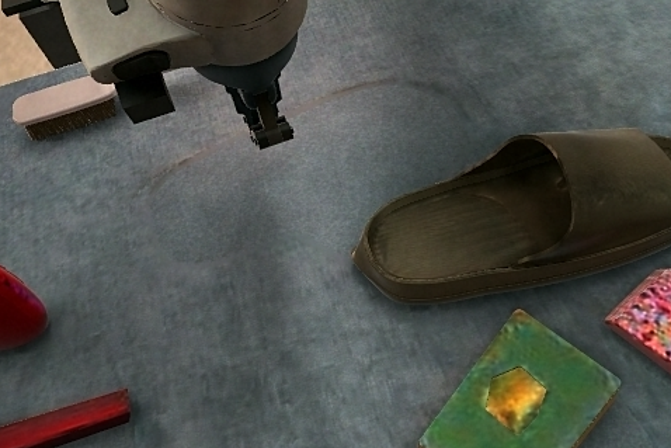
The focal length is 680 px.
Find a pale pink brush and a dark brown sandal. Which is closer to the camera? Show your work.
Pale pink brush: at (63, 108), depth ≈ 65.2 cm
Dark brown sandal: at (438, 231), depth ≈ 52.5 cm
Comparison: 52.5 < 65.2
Answer: dark brown sandal
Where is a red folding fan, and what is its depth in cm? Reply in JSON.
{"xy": [59, 431], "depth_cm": 49.7}
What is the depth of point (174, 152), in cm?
64.4
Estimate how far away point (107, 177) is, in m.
0.640
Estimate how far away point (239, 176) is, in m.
0.617
